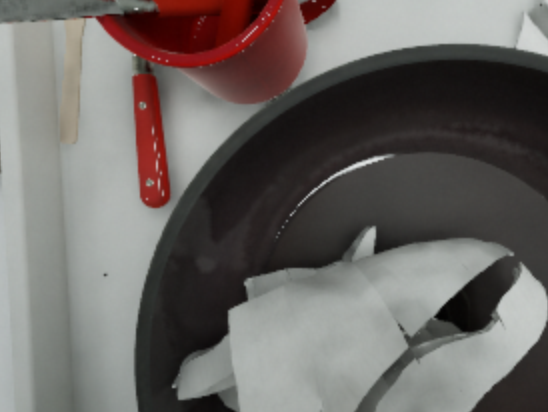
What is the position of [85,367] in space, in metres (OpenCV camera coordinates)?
(-0.115, 0.110, 0.252)

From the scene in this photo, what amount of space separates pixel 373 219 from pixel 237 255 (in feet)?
0.296

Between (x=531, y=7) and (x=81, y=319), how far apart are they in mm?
372

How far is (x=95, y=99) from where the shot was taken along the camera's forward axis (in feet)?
0.796

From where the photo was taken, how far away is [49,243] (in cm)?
24.1

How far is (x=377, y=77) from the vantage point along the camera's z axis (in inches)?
5.40

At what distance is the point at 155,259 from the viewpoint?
0.168 metres

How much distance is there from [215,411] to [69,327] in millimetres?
120

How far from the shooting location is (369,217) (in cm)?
18.6

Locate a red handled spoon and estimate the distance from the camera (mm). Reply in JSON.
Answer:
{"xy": [155, 175], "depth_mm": 220}

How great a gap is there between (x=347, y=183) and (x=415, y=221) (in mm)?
51

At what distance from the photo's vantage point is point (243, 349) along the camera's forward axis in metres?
0.132

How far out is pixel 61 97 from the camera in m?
0.249

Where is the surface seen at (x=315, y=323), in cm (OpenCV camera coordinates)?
(2.3, 5.1, 13.1)

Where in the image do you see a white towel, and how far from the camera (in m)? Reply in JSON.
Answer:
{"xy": [329, 391], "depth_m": 0.111}

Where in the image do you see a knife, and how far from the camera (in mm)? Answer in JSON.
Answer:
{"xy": [53, 7], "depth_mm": 137}

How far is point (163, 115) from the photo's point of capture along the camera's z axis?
0.229 m

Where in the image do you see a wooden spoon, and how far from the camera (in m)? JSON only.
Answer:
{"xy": [75, 33], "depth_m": 0.244}
